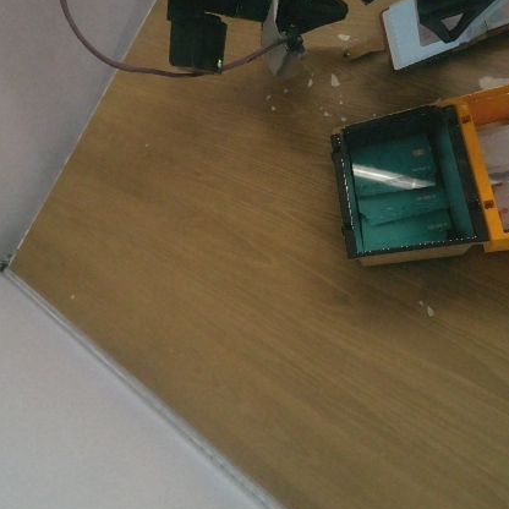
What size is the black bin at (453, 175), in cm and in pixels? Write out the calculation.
True size ≈ 17.5 cm
Opposite edges: (384, 115), (421, 259)
Size in pixels = sqrt((421 - 384)^2 + (259 - 115)^2) = 149 px
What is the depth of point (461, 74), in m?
0.445
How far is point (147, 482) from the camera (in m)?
0.360
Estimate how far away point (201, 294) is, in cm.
50.8
